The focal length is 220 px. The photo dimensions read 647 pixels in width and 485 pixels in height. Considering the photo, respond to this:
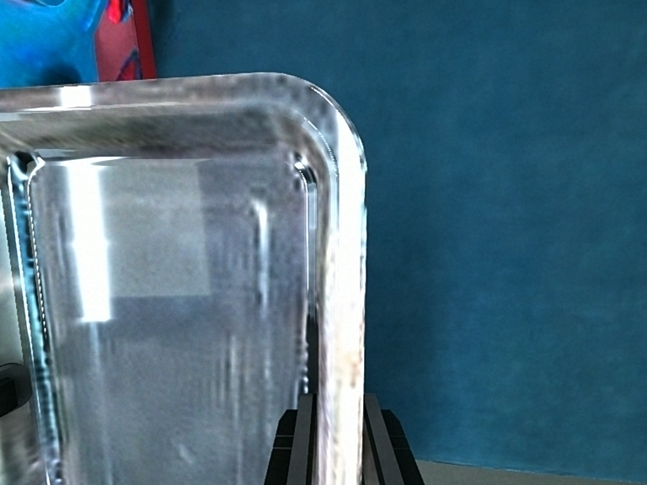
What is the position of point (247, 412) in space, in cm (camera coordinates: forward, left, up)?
(10.5, 3.6, -8.1)

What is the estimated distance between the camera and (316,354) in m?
0.094

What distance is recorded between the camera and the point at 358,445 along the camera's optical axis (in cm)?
8.1

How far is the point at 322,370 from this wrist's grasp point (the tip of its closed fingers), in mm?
22

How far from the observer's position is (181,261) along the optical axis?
0.102m

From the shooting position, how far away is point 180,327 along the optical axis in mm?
106

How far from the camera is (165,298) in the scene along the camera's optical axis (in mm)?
105

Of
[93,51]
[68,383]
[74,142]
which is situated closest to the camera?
[74,142]

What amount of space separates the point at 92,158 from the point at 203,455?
15.3 cm

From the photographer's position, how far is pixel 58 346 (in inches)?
4.61

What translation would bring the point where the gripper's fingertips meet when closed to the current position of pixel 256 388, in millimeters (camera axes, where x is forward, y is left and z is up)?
(17, 37, 4)

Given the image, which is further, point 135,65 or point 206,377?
point 135,65

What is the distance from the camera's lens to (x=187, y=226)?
10.0 cm

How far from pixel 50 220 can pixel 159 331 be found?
0.255ft

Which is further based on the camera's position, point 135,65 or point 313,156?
point 135,65

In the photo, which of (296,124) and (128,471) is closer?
(296,124)

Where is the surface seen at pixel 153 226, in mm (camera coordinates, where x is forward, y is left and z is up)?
(102, 78, 7)

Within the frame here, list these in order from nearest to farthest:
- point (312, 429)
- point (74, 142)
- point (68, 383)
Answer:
point (312, 429) < point (74, 142) < point (68, 383)

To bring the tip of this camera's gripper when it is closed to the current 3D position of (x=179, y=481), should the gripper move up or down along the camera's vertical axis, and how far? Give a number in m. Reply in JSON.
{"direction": "down", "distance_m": 0.052}

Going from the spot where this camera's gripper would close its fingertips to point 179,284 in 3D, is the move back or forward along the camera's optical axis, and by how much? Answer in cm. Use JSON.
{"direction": "forward", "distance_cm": 1.8}

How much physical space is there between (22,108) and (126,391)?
0.133 metres

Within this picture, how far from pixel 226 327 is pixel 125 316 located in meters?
0.053

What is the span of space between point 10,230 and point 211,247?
0.344 feet

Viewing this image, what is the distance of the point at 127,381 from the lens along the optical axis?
4.45 inches

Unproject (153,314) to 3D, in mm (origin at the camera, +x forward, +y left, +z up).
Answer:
(107, 82, -35)

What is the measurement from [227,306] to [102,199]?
7.8 centimetres

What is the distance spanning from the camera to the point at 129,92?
79mm
